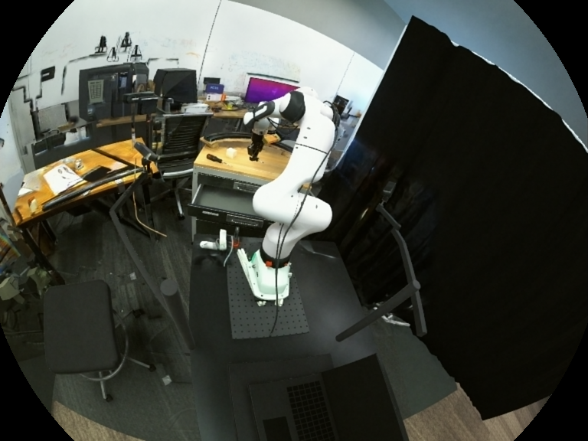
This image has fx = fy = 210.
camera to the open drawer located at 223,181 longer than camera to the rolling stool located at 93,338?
Yes
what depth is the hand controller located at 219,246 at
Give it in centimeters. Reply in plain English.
Roughly 87.0 centimetres from the viewpoint.
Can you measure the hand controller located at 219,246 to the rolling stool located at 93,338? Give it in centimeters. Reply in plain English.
Just about 77.3 centimetres.
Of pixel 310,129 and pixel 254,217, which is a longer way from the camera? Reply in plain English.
Pixel 254,217 is the farther one.
